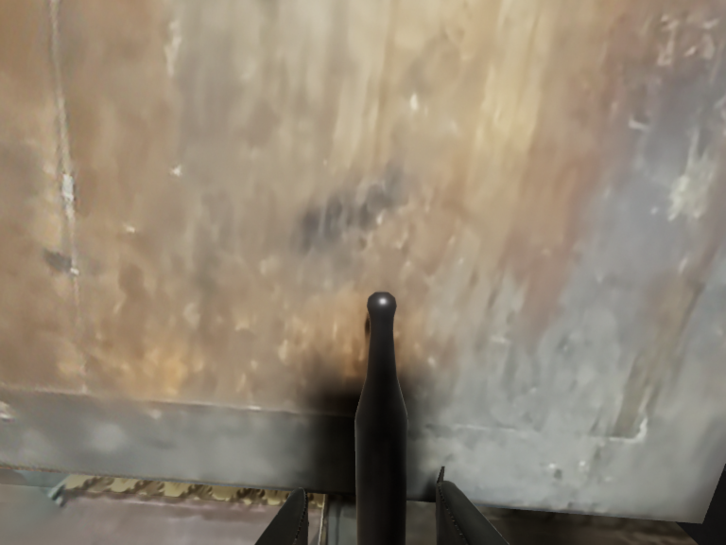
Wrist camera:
Input: How do I get my jaws over to the spot at pixel [46, 104]? Need all three directions. Roughly is fine.
Output: Left: 7 centimetres; up: 9 centimetres; forward: 1 centimetre.
Input: How do I get my jaws over to the spot at pixel [137, 73]? Need all three directions. Roughly is fine.
Output: Left: 5 centimetres; up: 10 centimetres; forward: 1 centimetre.
Input: How do I get my jaws over to the spot at pixel [598, 452]? Need all three directions. Roughly is fine.
Output: Right: 6 centimetres; up: 1 centimetre; forward: 1 centimetre.
